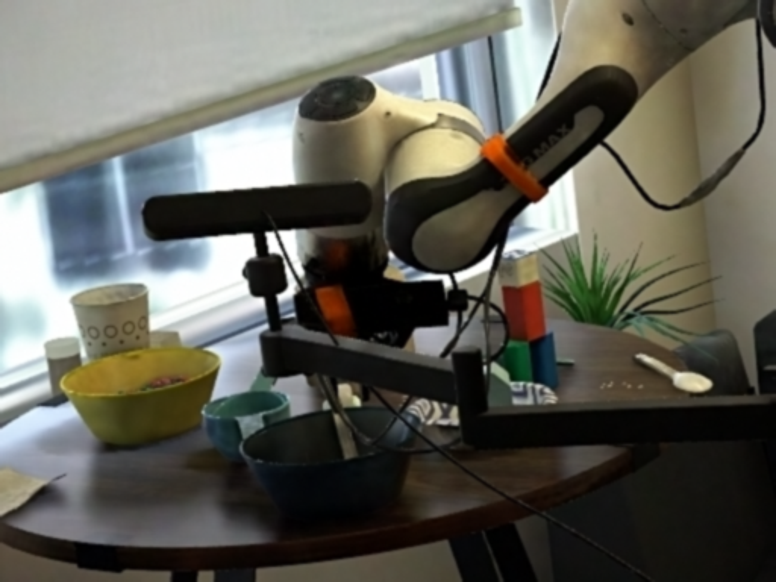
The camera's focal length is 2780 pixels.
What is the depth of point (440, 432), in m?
2.77
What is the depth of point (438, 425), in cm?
275.8
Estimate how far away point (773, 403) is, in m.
1.86
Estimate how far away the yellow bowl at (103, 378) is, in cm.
291.7
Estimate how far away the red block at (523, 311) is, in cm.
297.9
